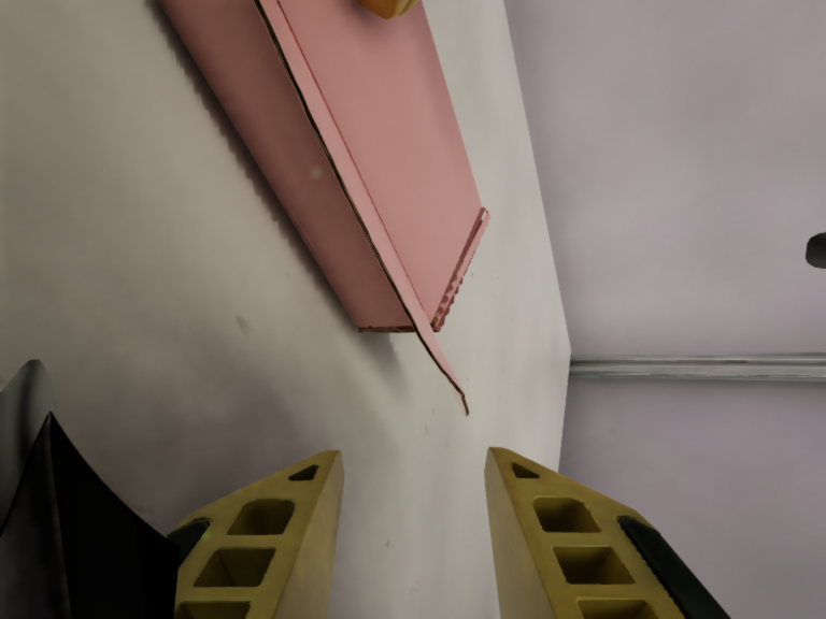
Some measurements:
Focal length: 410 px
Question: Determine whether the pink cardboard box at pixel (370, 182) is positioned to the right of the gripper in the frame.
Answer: no

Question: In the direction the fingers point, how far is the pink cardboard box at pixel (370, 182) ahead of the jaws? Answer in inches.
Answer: approx. 2.5 inches

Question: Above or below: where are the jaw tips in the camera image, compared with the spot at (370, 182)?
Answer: below

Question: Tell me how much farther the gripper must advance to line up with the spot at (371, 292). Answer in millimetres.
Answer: approx. 73 millimetres

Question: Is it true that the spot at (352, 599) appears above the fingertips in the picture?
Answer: no

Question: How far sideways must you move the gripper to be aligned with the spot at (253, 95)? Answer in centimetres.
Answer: left by 5.0 centimetres

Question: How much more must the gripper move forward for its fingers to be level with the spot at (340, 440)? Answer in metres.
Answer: approx. 0.044 metres

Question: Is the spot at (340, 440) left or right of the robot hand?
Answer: left

